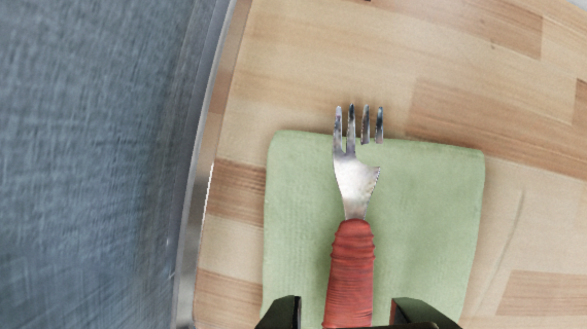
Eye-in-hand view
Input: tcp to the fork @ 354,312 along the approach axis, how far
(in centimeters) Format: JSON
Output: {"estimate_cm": 1.4}
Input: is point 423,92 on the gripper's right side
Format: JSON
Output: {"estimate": true}
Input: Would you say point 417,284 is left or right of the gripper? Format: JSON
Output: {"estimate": "right"}
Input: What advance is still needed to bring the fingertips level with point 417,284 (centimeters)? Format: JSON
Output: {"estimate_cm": 2.5}
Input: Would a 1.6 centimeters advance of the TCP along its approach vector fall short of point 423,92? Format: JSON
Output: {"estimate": true}
